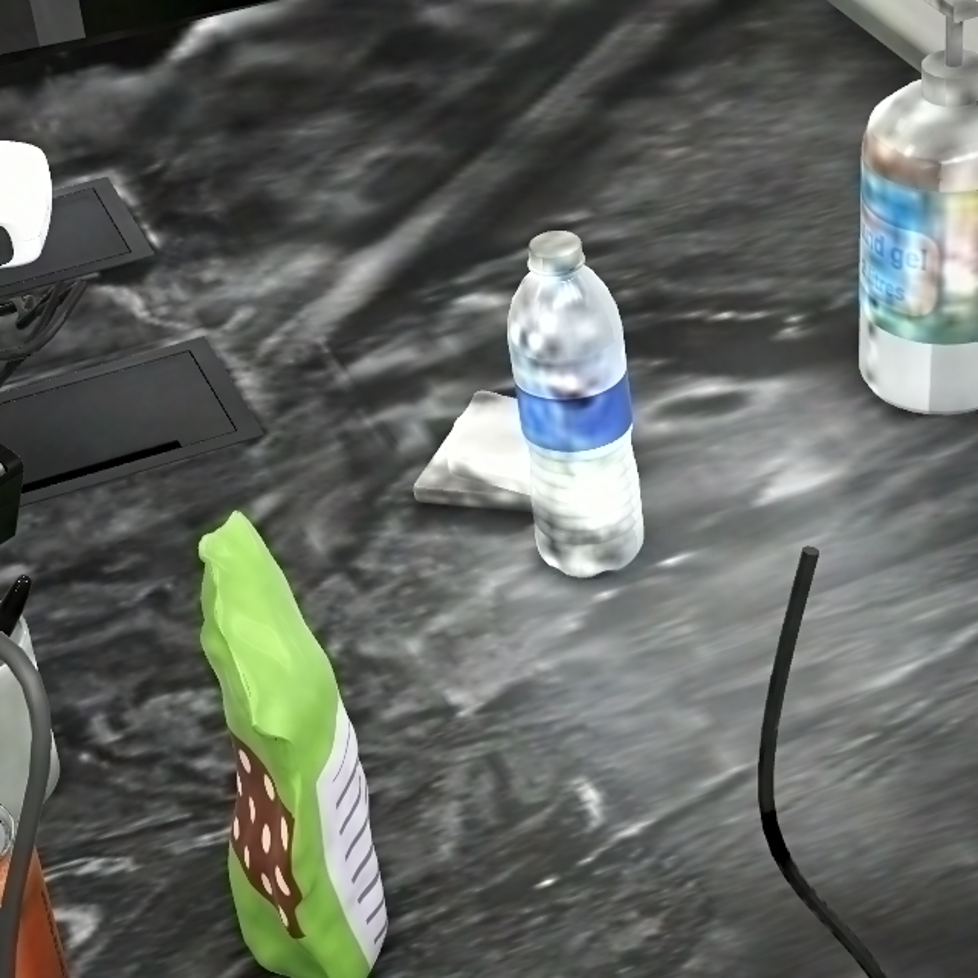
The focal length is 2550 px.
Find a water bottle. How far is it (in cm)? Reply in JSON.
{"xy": [602, 529], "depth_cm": 143.3}
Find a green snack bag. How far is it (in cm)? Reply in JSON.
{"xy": [297, 830], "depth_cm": 112.4}
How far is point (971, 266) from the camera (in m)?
1.482
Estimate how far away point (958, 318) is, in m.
1.503
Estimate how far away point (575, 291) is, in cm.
136.1
